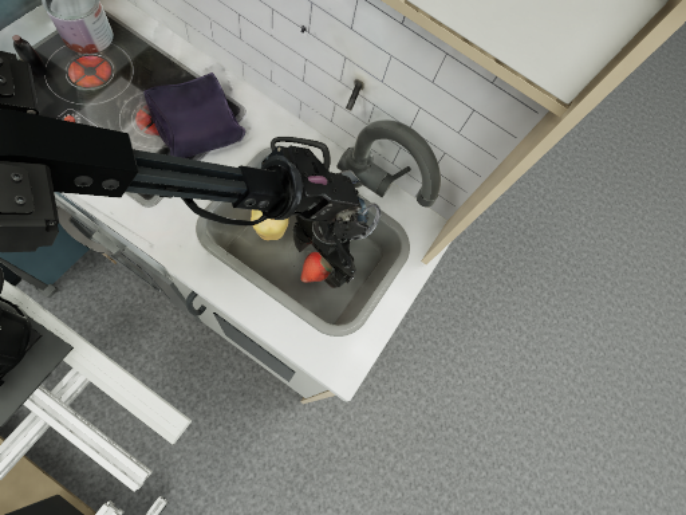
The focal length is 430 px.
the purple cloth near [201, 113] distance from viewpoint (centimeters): 55.8
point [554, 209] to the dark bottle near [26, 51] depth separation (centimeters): 87.9
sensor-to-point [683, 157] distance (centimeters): 156.6
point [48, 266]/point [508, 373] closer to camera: point [48, 266]
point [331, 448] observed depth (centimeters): 104.4
